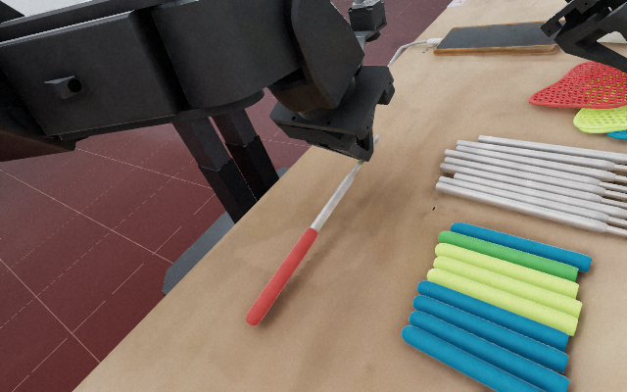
is the camera less than 0.2 metres away from the grey telescopic rod at (618, 158)
Yes or no? -> No.
Does the green handle grip at (472, 246) lie farther from the camera than the blue grip at (485, 309)? Yes or no? -> Yes.
0.1 metres: is the spot at (457, 320) farther than that from the camera? Yes or no? -> Yes.
What's the distance from my viewpoint to the spot at (58, 24)? -> 0.221 metres.
For this image, determine the depth of the spot at (313, 116). -> 0.318 metres.
